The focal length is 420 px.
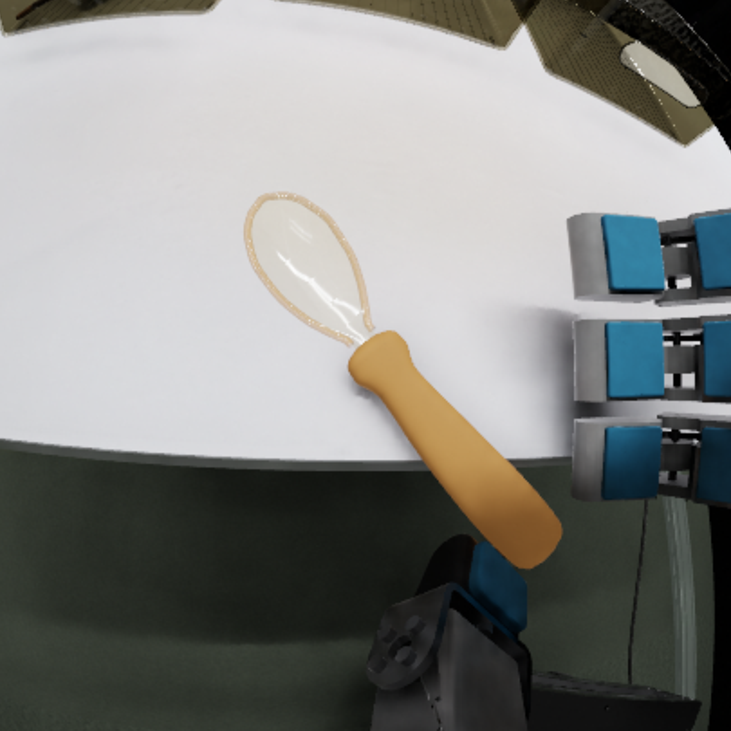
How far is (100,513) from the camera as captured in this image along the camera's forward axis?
25.34 inches

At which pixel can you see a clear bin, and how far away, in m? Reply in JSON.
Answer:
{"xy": [639, 56], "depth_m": 0.272}

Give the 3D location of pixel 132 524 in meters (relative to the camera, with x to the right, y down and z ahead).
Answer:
(-0.436, 0.274, 0.653)

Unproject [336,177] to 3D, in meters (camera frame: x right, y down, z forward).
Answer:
(-0.012, -0.067, 0.141)

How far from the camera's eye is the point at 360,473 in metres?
0.772

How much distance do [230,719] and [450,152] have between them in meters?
0.889

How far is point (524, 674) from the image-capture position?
7.6 centimetres

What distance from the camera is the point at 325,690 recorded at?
616mm

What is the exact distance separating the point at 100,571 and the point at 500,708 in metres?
0.817

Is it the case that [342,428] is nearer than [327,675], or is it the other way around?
[342,428]

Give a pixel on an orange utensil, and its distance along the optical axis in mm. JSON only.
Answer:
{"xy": [466, 461], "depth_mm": 108}

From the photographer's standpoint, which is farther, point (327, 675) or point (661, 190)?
point (327, 675)

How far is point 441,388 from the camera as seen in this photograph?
0.123 metres

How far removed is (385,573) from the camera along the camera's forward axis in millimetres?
717

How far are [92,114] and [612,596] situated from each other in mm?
1161

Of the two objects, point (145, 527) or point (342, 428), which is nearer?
point (342, 428)

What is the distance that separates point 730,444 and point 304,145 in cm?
17.4

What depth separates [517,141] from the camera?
17.3 centimetres

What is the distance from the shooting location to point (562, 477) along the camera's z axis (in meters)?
0.854
